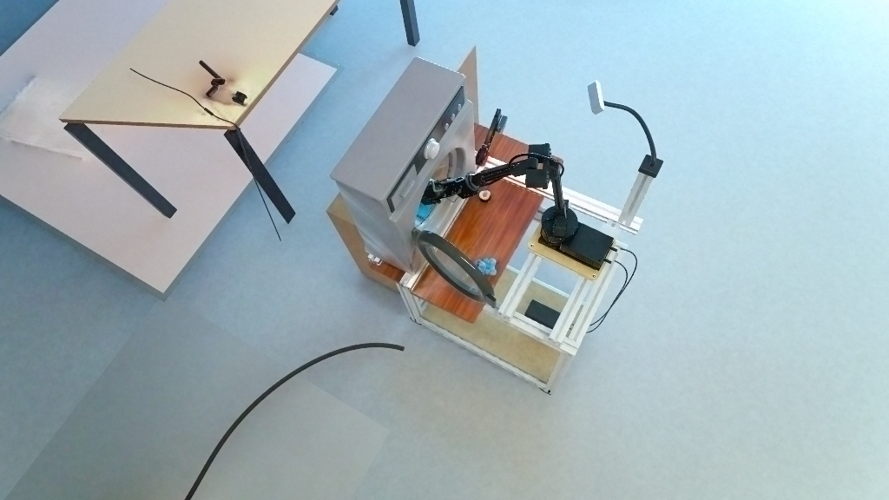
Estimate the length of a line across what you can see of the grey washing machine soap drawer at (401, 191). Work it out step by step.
Actual size ≈ 10.2 cm
Opposite edges: (392, 205), (415, 170)
Size in the image = √((415 - 392)² + (205 - 170)²) = 42 px
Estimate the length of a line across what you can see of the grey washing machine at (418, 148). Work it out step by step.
Actual size ≈ 50.0 cm
Opposite edges: (363, 239), (464, 74)
Size in the image = √((464 - 363)² + (239 - 74)²) = 193 px
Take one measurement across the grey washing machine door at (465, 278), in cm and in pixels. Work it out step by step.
Actual size ≈ 28.2 cm
Opposite edges: (416, 229), (495, 308)
Size in the image = √((495 - 416)² + (308 - 229)²) = 112 px
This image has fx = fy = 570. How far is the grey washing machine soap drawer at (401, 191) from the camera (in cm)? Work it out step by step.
Depth = focal length · actual size / size in the image = 570 · 10.2 / 42 = 138.4 cm
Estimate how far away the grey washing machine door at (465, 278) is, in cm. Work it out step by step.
Depth = focal length · actual size / size in the image = 570 · 28.2 / 112 = 143.5 cm
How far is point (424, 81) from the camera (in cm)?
136.5
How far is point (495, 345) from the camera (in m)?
2.200
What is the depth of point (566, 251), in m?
1.590
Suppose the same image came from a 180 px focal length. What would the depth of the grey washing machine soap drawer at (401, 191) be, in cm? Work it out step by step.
Depth = focal length · actual size / size in the image = 180 · 10.2 / 42 = 43.7 cm
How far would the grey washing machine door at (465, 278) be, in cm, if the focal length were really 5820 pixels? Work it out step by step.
Depth = focal length · actual size / size in the image = 5820 · 28.2 / 112 = 1465.4 cm
